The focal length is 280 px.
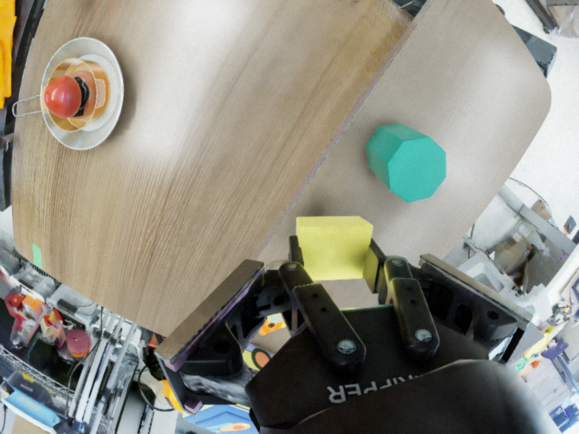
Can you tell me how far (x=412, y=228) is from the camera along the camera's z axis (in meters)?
0.21

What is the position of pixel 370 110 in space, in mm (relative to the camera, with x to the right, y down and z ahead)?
(51, -67, 160)

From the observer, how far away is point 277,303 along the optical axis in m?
0.12

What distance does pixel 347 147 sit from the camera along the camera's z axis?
17.2cm

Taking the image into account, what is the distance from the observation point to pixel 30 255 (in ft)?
1.19

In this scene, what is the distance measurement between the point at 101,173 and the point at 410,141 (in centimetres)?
35.5

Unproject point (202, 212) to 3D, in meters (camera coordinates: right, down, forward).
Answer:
(-0.110, -0.005, 0.335)

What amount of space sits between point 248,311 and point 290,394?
0.06m

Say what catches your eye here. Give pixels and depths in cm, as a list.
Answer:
- green octagonal block [406, 150]: 13.2 cm
- red tomato [66, 101]: 19.6 cm

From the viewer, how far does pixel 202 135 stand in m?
0.29

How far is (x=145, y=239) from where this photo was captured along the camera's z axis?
1.153ft

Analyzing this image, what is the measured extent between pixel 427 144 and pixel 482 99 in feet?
0.28

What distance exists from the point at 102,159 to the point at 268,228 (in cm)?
23.9

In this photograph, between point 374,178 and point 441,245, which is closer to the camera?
point 374,178

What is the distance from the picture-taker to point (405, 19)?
0.751ft

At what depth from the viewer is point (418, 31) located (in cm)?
13.4

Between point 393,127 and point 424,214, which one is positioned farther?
point 424,214

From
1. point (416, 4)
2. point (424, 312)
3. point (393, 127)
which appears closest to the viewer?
point (424, 312)
